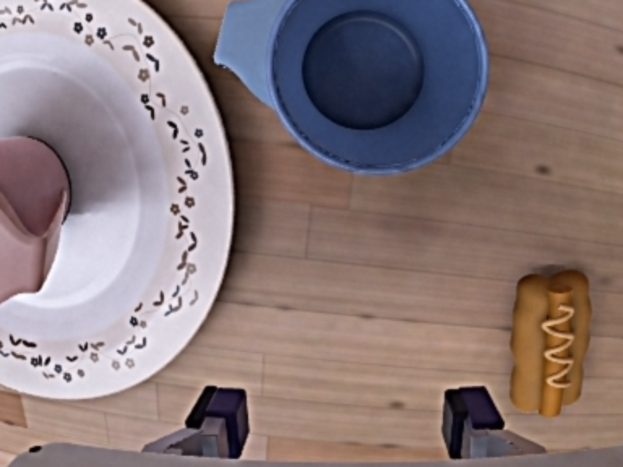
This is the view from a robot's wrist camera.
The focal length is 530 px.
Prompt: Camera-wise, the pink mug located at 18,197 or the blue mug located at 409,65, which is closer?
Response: the pink mug

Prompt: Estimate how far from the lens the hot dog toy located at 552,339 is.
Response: 28.9 centimetres

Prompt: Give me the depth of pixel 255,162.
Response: 29.0 centimetres

